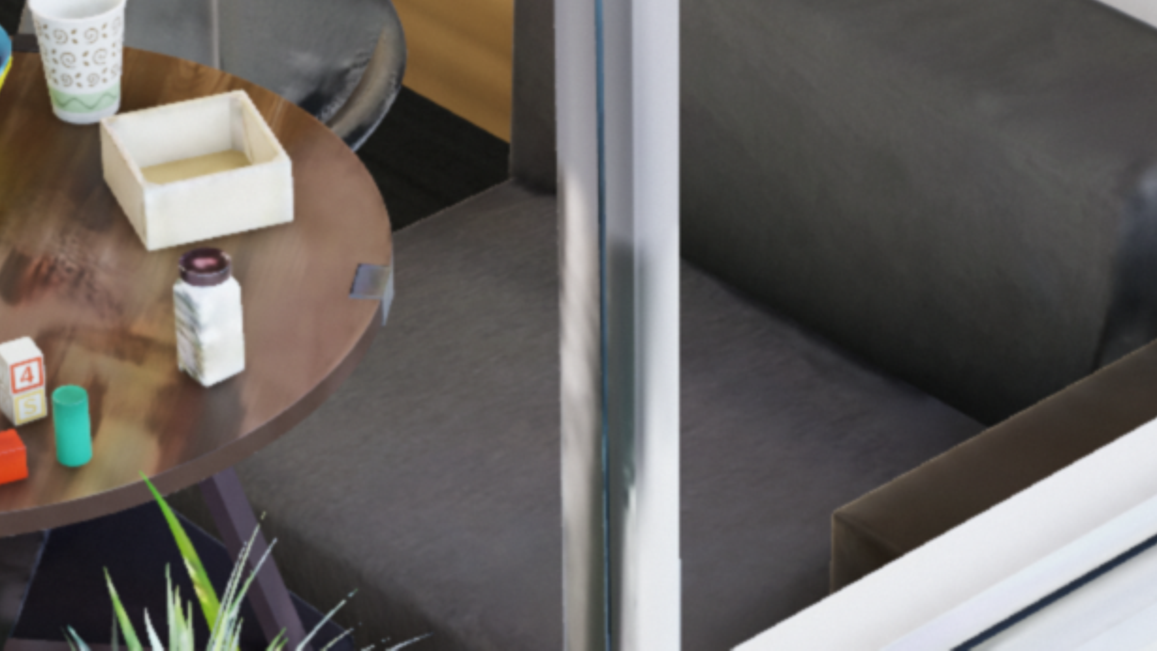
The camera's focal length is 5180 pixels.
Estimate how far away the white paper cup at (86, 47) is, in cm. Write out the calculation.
Actual size ≈ 7.2 cm
Edges: (39, 47), (121, 47)
Size in pixels = 121 − 39 = 82 px
Distance from the camera = focal length × actual size ÷ size in pixels = 5180 × 7.2 ÷ 82 = 454.8 cm
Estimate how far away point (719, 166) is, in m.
5.446
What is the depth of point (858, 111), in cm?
524.9
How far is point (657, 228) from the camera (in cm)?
366.7
